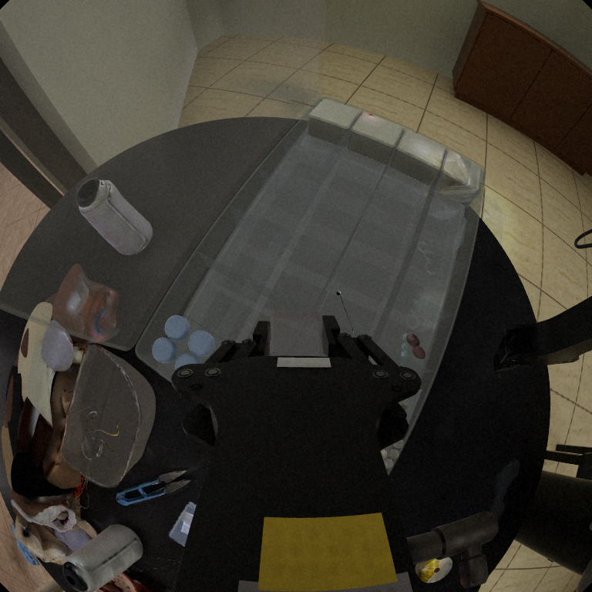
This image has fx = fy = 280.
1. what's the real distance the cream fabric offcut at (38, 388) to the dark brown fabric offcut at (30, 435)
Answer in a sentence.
I'd say 5.6 centimeters.
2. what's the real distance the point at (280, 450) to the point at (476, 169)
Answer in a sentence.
I'd say 34.1 centimeters.
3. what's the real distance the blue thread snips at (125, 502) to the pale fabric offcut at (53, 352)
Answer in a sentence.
I'd say 17.9 centimeters.
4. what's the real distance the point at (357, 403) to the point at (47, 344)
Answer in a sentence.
I'd say 30.0 centimeters.
